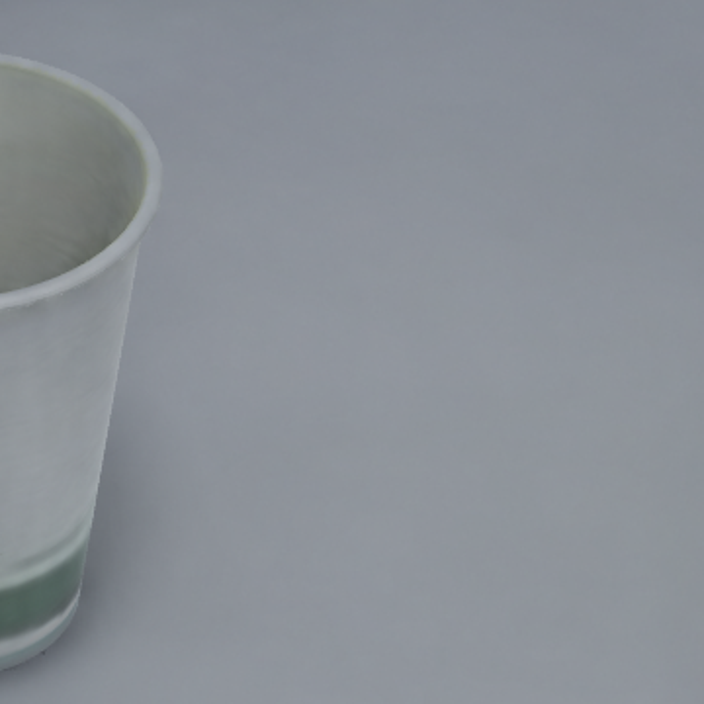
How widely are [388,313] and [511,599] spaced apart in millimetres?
103

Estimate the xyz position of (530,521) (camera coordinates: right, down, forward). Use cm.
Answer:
(3.8, 3.6, 120.7)

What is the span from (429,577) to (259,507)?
0.140ft

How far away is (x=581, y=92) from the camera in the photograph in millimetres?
1337

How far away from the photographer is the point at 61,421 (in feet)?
3.676

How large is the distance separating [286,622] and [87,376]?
0.288 feet

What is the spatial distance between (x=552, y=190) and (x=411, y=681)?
179mm

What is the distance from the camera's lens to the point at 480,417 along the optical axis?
123.6cm

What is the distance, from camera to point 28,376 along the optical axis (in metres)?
1.104

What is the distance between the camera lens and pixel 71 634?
1173 mm

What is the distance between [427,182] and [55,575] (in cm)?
19.1

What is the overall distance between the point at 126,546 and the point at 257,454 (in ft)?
0.140

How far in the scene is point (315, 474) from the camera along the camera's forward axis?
3.996 ft

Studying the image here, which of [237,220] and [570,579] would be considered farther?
[237,220]

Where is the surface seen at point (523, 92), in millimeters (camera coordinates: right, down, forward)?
(41, -61, 1337)

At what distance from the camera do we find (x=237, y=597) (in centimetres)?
118.4

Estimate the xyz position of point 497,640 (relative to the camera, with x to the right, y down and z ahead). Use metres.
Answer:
(0.030, 0.060, 1.175)

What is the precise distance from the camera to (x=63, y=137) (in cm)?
115.0

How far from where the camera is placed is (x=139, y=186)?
3.693 feet
